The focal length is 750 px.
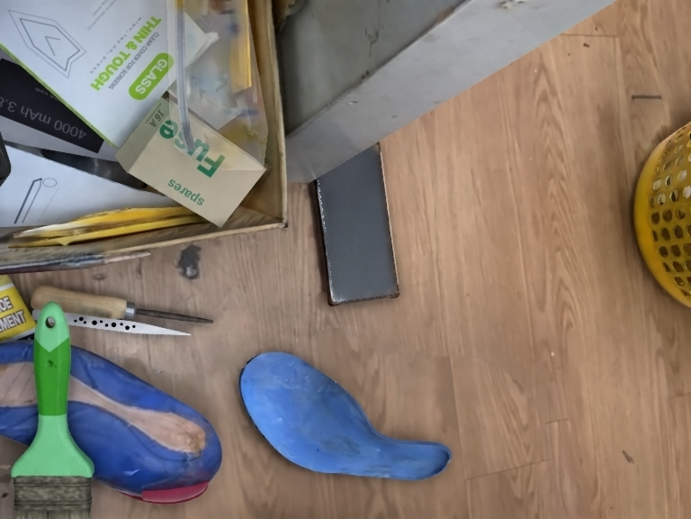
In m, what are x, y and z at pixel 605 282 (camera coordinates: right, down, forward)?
(0.321, 0.028, 0.923)

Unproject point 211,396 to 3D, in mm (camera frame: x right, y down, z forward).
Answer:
(-129, 131, 722)

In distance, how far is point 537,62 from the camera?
0.910 metres

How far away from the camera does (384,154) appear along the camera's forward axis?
81.8 centimetres

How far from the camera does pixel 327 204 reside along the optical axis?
0.776m

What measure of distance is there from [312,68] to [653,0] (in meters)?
0.677

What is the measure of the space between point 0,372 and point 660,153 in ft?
2.513

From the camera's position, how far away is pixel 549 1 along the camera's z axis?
1.162 feet

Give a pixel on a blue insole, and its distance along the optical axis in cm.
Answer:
(319, 418), 73.9 cm

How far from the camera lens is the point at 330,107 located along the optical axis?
0.509 metres

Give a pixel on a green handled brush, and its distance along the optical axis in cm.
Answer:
[47,484], 60.8 cm

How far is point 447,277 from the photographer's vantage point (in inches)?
32.91

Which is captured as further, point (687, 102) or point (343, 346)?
point (687, 102)

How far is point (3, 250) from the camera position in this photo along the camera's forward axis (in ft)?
1.693

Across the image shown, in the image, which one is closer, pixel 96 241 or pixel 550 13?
pixel 550 13

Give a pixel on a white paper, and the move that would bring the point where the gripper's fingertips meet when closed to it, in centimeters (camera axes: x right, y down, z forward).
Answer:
(81, 204), offset (-19.7, -1.8, 46.8)

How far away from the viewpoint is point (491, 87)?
2.889 ft

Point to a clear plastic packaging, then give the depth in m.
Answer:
[217,83], 0.494 m

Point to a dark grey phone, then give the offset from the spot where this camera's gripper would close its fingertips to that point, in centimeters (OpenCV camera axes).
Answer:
(366, 268), offset (2.2, 3.3, 69.6)

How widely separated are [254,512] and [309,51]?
0.447 metres

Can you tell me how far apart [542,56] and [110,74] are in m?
0.585

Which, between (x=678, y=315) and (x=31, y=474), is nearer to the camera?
(x=31, y=474)
